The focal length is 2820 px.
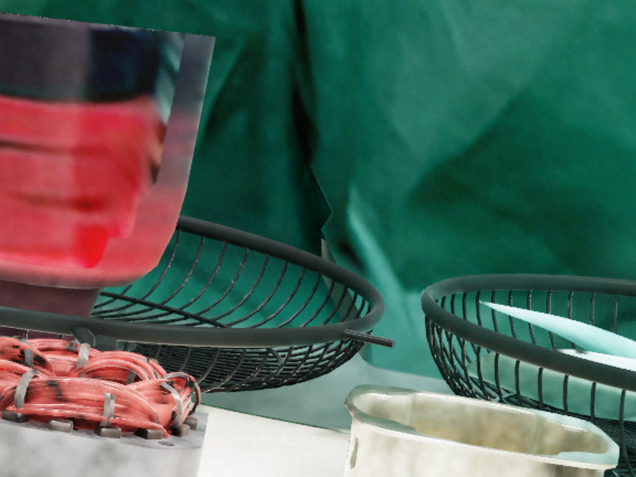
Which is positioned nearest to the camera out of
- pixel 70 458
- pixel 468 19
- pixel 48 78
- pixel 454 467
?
pixel 70 458

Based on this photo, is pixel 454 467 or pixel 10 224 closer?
pixel 454 467

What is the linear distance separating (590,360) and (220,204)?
316 millimetres

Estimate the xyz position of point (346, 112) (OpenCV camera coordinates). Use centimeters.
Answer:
(1.2, -5.5, 123.3)

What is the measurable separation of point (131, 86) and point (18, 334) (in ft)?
0.361

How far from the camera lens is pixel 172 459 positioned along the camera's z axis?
2.611 feet

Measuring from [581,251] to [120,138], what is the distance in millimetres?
264

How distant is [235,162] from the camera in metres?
1.247

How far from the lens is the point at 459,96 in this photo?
1230 millimetres

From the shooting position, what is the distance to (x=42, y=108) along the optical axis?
1045 millimetres

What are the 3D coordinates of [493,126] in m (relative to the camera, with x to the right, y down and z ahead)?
(0.076, -0.049, 1.232)

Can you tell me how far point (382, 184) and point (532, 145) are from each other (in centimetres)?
6.8

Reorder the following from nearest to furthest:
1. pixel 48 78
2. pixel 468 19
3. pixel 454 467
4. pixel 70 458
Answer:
1. pixel 70 458
2. pixel 454 467
3. pixel 48 78
4. pixel 468 19

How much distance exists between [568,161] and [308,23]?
0.421 feet

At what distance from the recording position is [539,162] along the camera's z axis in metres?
1.234

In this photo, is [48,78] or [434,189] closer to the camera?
[48,78]

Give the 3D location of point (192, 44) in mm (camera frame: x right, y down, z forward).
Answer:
(-48, -74, 1071)

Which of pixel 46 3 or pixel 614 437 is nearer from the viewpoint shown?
pixel 614 437

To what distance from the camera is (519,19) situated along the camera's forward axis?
48.17 inches

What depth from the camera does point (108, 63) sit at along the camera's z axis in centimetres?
104.7

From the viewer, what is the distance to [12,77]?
1045 mm

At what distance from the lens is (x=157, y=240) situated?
3.565 ft

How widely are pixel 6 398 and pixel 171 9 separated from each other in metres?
0.464
